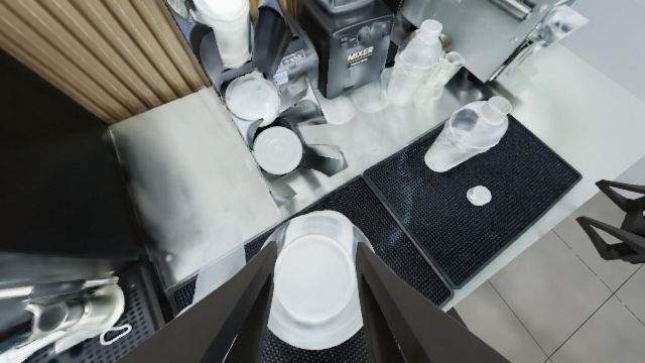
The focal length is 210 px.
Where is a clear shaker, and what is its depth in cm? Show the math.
Position in the image: (460, 139)
Edges: (425, 153), (510, 110)
Size in pixels = √((510 - 425)² + (153 - 110)²) = 95 px
Real size ≈ 18.0 cm
Depth = focal length × real size / size in pixels = 210 × 18.0 / 95 = 39.8 cm
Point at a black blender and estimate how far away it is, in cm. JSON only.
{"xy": [366, 43], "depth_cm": 48.3}
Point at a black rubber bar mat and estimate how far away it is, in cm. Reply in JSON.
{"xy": [522, 170], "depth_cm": 51.7}
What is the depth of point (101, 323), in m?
0.339
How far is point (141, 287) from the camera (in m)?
0.371
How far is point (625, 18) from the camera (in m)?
0.790
